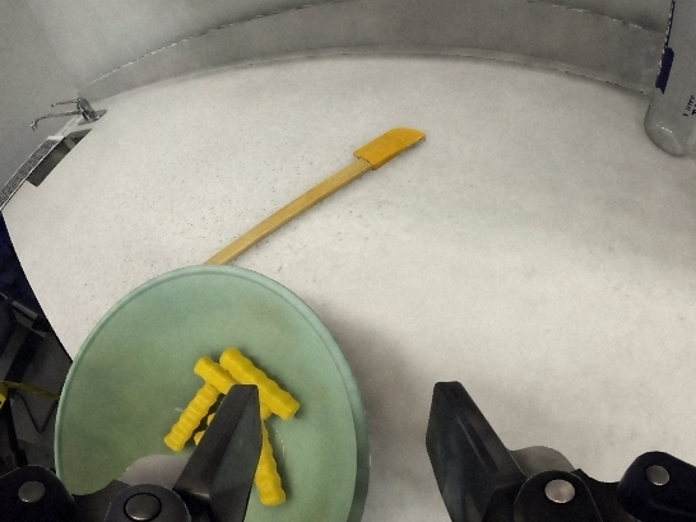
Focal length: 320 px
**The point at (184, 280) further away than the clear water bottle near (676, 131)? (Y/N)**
N

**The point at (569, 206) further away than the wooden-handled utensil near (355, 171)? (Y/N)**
N

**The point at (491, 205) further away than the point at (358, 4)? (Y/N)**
N

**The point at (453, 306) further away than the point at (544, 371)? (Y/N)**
Y

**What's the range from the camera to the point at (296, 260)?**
25 centimetres

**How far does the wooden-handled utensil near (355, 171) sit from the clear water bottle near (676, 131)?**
36 centimetres

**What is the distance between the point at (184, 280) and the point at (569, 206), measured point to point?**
28 centimetres

